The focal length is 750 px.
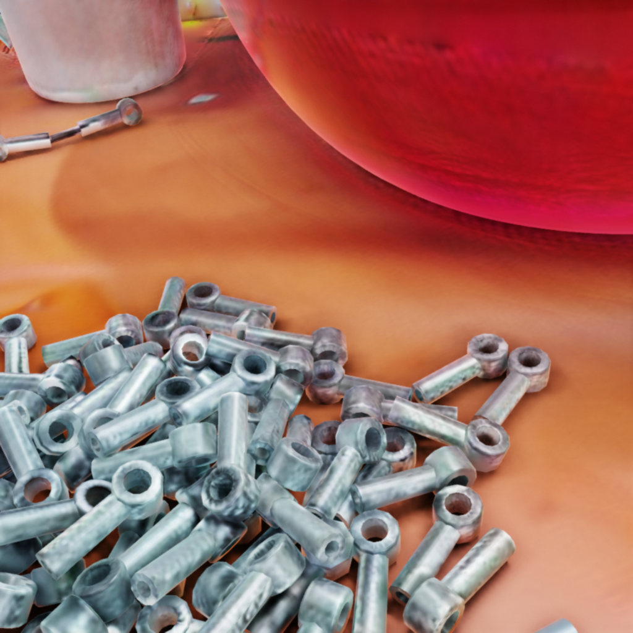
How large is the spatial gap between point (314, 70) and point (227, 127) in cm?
11.5

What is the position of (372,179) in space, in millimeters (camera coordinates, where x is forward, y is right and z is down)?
(278, 21, -51)

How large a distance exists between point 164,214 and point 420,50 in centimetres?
12.3

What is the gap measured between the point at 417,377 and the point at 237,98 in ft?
0.66

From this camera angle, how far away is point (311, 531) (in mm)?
141

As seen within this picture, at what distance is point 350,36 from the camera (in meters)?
0.19

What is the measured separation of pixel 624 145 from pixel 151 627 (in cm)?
15.2

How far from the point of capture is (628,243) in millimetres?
234

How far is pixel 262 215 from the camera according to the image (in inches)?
10.40

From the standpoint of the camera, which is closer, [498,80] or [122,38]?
[498,80]

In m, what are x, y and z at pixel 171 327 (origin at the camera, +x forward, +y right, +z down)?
(0.208, -0.040, 0.003)

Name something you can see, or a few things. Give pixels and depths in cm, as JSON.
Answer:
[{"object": "metal rod", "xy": [104, 123], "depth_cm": 32.3}, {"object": "metal eye bolt", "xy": [394, 488], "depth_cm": 15.6}]

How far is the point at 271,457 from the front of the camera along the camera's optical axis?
0.16m

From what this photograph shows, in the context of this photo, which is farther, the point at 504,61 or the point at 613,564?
the point at 504,61

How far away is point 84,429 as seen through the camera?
0.540 ft

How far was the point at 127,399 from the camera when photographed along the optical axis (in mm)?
172

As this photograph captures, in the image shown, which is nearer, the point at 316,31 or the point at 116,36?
the point at 316,31

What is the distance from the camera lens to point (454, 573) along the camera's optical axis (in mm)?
143
